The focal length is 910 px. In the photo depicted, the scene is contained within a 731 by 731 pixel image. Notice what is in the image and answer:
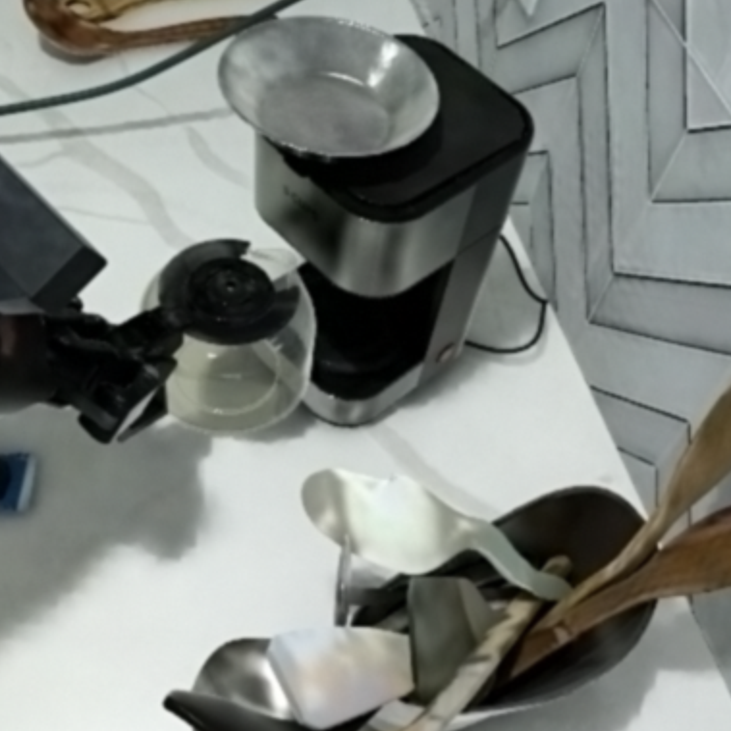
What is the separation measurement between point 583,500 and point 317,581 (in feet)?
0.679

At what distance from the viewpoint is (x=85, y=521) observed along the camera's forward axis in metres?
0.678

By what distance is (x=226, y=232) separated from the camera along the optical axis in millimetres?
867

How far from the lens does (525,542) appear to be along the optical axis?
2.190ft

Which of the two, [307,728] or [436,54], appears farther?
[436,54]

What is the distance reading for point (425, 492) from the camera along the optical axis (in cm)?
54.0

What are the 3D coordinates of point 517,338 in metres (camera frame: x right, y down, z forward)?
(0.143, -0.024, 0.837)

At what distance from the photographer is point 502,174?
61.1cm

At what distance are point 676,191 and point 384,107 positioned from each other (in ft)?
0.729

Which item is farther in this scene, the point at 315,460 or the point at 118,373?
the point at 315,460

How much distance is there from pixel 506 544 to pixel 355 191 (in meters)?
0.239

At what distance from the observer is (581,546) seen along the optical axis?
65.4cm

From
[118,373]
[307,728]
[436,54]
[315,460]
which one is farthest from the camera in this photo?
[315,460]

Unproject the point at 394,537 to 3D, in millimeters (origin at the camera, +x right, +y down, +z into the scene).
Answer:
(18, 103, 540)

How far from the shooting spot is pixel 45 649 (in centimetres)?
62.0

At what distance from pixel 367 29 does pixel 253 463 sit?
33.4cm

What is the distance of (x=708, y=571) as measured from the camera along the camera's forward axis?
21.39 inches

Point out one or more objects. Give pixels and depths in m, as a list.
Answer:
- wooden spoon (703, 454): 0.548 m
- pale utensil (434, 529): 0.545 m
- glass coffee pot (251, 294): 0.625 m
- dark cable (76, 97): 0.861 m
